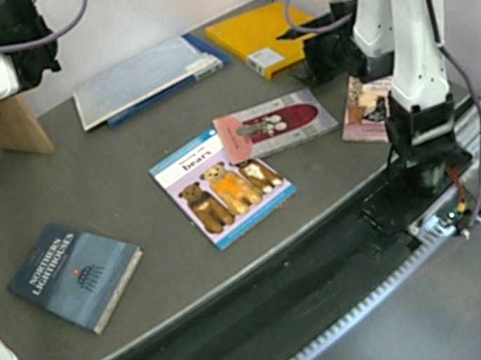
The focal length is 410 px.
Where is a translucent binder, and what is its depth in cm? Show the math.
Location: (99, 94)
Edges: (77, 110), (196, 47)
Span in the image = sqrt((196 - 77)^2 + (110 - 47)^2) = 135 px
Physical span ≈ 33.0 cm
Distance = focal length * physical span / span in the image = 410 * 33.0 / 135 = 100.2 cm
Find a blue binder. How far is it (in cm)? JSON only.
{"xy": [168, 92], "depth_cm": 88.6}
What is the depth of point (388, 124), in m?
0.502
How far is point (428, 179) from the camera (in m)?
0.512
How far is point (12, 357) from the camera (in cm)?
34.4
